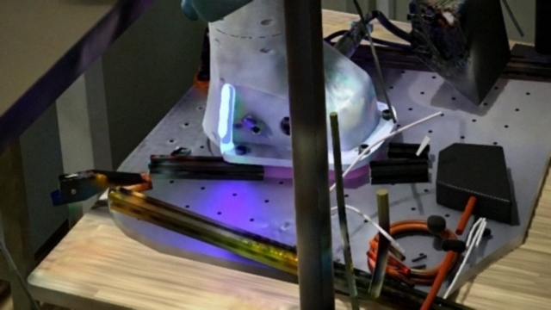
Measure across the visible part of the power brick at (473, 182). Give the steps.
Physical size ≈ 8.1 cm
Edge pixels: (435, 180), (509, 185)
Size in the image = √((509 - 435)² + (185 - 180)²) = 74 px
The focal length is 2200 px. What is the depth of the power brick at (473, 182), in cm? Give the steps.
Depth = focal length · physical size / size in the image = 2200 · 8.1 / 74 = 240.8 cm
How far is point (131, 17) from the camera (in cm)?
253.8
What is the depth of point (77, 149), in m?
3.58
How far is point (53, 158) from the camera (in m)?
3.72
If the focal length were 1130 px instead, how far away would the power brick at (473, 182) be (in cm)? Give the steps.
Depth = focal length · physical size / size in the image = 1130 · 8.1 / 74 = 123.7 cm
